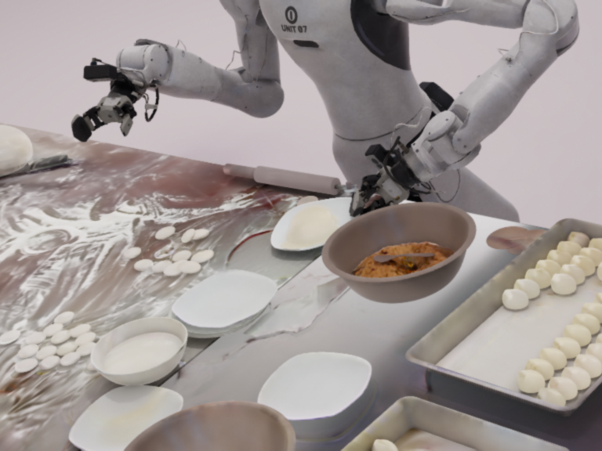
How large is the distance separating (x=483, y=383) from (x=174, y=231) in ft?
3.226

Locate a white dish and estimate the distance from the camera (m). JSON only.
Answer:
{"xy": [150, 359], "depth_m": 2.590}

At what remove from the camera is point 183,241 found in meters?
3.016

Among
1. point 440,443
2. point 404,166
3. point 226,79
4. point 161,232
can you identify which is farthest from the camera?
point 226,79

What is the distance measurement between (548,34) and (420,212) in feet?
1.383

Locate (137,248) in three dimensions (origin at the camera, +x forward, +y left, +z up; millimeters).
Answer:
(3026, 343, -49)

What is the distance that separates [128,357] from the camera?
261.3cm

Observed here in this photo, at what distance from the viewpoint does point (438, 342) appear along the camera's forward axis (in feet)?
8.036

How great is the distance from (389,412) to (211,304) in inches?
22.13

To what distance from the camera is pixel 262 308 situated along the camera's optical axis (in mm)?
2653

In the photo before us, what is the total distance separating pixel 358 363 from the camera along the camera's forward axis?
2465mm

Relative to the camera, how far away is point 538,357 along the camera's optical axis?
238.5cm

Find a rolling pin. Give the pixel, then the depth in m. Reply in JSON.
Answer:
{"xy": [328, 182], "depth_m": 3.039}

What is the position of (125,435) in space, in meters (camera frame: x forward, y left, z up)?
(2.447, 0.297, -0.357)

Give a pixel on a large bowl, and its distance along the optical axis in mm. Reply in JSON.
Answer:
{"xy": [455, 236], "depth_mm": 2717}

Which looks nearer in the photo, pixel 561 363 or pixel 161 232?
pixel 561 363

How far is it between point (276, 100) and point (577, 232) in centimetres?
100.0

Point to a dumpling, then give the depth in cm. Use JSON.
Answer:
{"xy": [586, 362], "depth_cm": 229.9}

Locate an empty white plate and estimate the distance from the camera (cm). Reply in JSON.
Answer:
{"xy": [336, 383], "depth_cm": 244.3}

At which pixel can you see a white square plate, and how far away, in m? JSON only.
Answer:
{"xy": [279, 238], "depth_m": 2.917}

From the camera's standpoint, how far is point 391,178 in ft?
9.204

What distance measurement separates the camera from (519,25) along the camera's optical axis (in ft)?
9.436

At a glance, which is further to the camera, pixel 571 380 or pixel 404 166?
pixel 404 166
